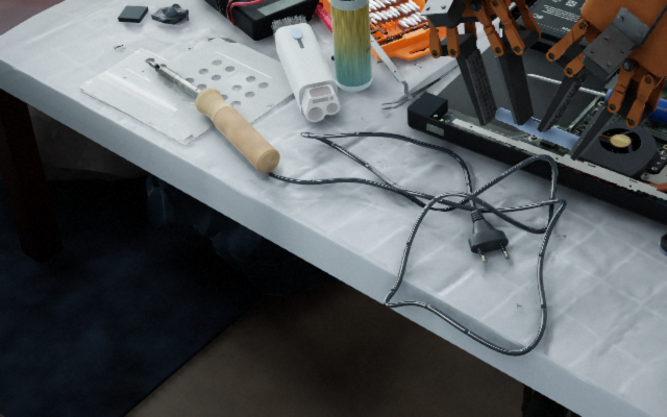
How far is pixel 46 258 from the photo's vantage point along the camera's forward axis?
2236 mm

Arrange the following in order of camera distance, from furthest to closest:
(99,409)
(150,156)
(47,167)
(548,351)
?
(47,167) → (99,409) → (150,156) → (548,351)

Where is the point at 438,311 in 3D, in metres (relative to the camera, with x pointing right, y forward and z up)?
(0.083, 1.070, -0.081)

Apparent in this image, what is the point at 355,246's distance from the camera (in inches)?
44.57

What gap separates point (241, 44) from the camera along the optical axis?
1.37 m

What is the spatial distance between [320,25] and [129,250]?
3.113ft

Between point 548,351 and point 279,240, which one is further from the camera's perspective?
point 279,240

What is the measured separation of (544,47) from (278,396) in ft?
2.80

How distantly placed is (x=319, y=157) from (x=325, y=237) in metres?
0.11

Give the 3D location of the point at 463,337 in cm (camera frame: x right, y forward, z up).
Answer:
(10.3, 108.2, -10.3)

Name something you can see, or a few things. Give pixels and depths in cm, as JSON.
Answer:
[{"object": "yellow green bottle", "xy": [352, 40], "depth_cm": 125.8}, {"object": "black block", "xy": [126, 14], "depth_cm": 141.9}, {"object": "wooden-handled soldering iron", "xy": [211, 103], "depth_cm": 125.6}, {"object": "black power cord", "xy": [493, 241], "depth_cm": 111.0}, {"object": "white cleaning brush", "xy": [306, 63], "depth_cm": 127.6}]

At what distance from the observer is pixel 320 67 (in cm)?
126.9

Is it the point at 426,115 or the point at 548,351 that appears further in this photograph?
the point at 426,115

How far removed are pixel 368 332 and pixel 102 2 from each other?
31.97 inches

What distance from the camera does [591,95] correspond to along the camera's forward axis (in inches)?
49.79

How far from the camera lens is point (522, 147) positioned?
1182mm

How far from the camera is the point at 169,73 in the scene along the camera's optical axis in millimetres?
1313

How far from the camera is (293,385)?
6.592 feet
